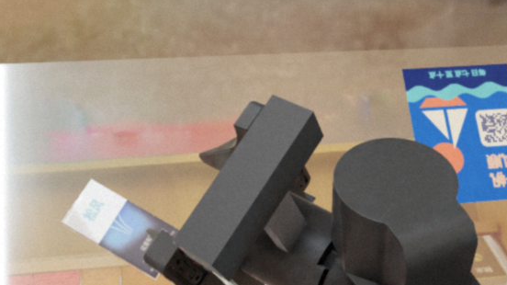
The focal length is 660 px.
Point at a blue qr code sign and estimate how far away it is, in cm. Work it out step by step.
Location: (471, 126)
Opposite edges: (452, 66), (484, 201)
Size in pixels = sqrt((484 - 452)^2 + (201 - 66)^2) = 139 px
Physical size ≈ 14.5 cm
Distance = focal length * physical size / size in pixels = 660 * 14.5 / 139 = 68.8 cm
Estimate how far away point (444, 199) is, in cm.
29.6
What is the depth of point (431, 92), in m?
0.683
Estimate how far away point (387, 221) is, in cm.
29.0
